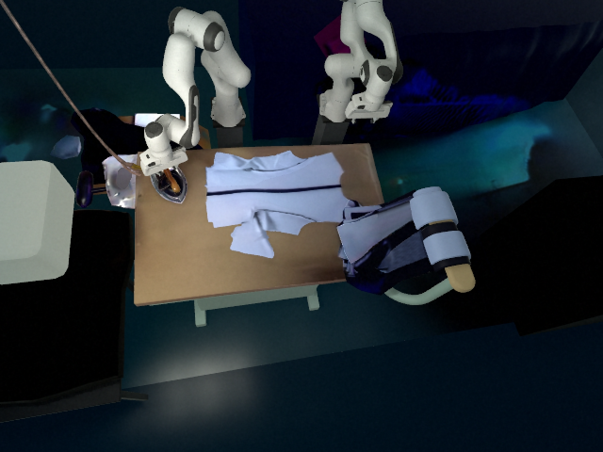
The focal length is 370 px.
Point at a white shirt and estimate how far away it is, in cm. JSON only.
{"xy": [299, 186], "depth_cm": 189.8}
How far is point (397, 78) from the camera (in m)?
1.58
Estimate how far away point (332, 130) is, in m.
2.17
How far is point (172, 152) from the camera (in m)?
1.61
